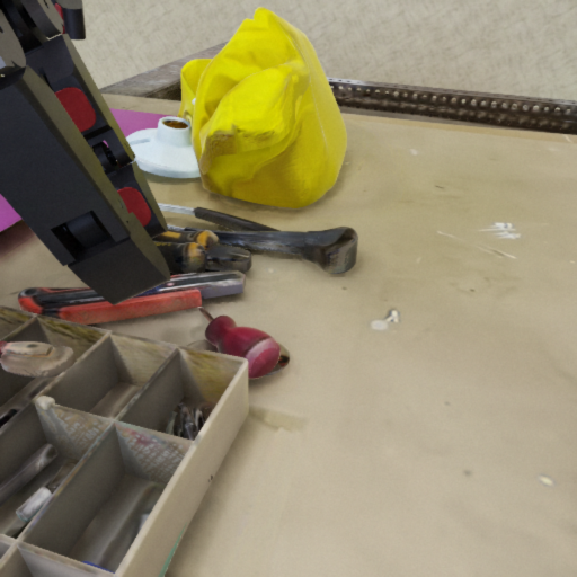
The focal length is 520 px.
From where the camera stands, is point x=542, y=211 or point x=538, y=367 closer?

point x=538, y=367

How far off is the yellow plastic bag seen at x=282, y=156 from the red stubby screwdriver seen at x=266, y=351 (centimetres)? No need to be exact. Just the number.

24

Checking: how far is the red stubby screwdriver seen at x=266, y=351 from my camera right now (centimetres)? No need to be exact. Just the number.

30

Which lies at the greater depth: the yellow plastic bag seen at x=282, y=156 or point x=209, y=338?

yellow plastic bag seen at x=282, y=156

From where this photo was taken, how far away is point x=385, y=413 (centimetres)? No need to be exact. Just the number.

30

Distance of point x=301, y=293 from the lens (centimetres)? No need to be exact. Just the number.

40

